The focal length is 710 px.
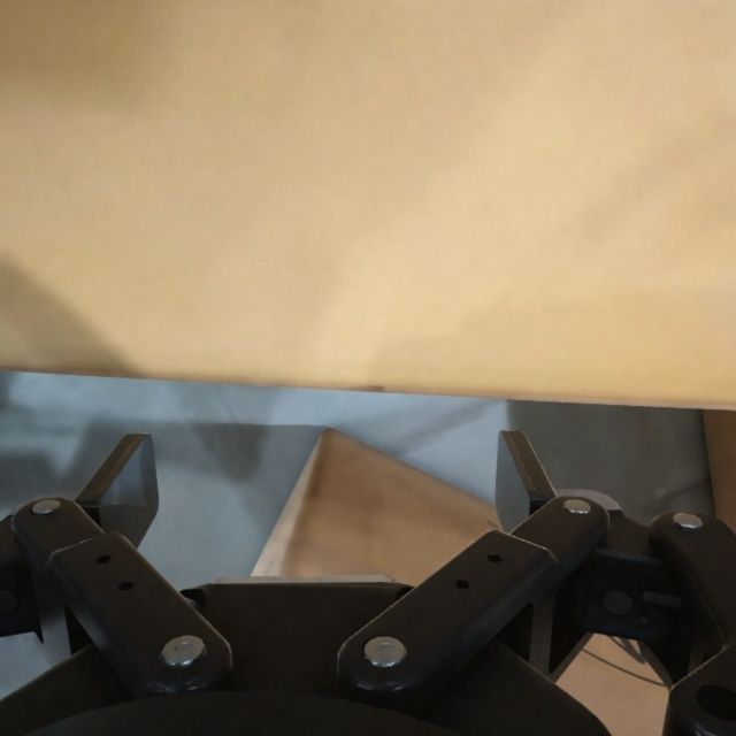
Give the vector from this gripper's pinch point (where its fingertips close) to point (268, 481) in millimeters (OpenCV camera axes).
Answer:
(-68, 68, 371)

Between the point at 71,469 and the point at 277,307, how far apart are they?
1.331ft

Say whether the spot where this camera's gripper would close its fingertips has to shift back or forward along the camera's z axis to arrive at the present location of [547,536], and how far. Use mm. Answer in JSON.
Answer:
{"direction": "back", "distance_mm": 68}

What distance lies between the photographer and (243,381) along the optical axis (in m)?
0.231

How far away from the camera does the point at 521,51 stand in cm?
21.5

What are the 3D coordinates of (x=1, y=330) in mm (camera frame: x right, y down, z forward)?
(-116, -12, 226)

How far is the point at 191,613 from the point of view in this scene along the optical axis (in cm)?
9.8

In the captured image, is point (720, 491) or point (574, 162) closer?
point (574, 162)

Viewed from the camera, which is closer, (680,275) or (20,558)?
(20,558)

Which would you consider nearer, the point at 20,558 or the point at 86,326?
the point at 20,558

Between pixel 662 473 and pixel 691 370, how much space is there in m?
0.368

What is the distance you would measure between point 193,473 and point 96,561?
0.465 meters

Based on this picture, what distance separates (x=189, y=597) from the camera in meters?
0.116

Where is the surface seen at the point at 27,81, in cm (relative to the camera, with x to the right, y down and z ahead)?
(-10.4, -8.7, 21.6)

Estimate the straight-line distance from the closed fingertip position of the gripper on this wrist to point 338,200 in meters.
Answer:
0.079

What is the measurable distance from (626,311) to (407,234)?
0.240 feet

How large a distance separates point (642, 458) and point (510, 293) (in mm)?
389

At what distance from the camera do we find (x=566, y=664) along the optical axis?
12.8cm

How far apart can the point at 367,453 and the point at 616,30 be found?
14.03 inches

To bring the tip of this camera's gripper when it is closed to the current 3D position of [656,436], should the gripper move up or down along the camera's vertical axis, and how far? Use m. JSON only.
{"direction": "down", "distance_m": 0.033}

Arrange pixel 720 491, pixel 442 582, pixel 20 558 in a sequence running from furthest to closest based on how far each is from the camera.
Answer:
1. pixel 720 491
2. pixel 20 558
3. pixel 442 582

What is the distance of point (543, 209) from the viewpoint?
221 millimetres

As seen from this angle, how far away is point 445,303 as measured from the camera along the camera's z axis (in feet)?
0.739

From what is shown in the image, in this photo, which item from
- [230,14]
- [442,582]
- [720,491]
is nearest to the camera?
[442,582]

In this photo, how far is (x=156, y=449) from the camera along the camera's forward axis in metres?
0.560

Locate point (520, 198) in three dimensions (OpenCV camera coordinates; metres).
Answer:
(0.047, -0.053, 0.221)

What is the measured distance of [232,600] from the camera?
0.111 m
